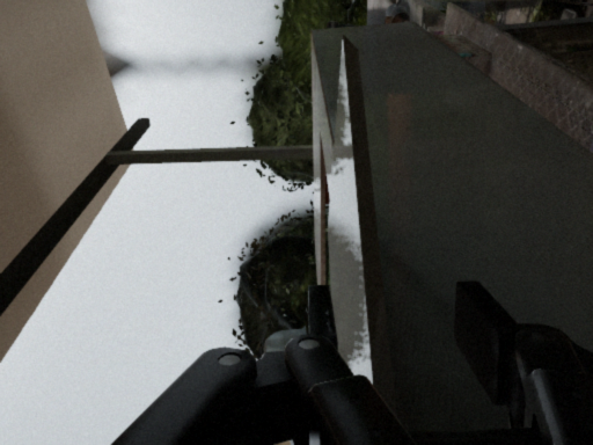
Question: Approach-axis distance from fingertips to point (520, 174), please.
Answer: 225 mm

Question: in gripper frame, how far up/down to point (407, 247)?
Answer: down by 23 mm

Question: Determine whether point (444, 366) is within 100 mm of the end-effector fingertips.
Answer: yes

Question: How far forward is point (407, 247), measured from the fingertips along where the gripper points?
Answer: 140 mm

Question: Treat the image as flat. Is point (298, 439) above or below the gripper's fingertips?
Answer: below

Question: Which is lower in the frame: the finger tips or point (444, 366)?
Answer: point (444, 366)

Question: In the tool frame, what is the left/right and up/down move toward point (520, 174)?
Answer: right by 135 mm, up by 7 mm

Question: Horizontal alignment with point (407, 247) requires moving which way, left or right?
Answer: right

